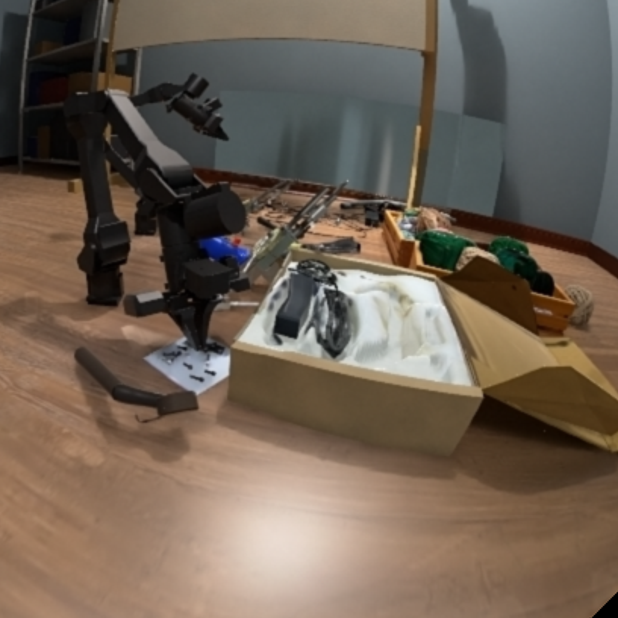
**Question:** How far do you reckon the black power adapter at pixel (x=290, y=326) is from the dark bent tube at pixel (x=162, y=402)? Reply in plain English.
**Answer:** Straight line: 20.0 centimetres.

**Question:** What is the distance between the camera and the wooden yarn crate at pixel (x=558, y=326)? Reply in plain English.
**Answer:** Looks like 71.1 centimetres.

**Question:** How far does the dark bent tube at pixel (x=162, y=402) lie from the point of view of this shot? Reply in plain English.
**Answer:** Around 33.1 centimetres.

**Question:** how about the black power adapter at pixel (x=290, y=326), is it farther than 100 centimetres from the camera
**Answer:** nope

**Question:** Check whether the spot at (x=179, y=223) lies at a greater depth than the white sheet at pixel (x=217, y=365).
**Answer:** nope

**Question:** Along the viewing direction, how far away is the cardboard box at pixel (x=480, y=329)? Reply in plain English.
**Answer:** The depth is 54.8 centimetres.

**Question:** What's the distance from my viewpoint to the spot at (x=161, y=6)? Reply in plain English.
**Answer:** 111.8 centimetres, roughly.

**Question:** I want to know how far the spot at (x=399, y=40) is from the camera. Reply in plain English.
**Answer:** Looks like 107.8 centimetres.

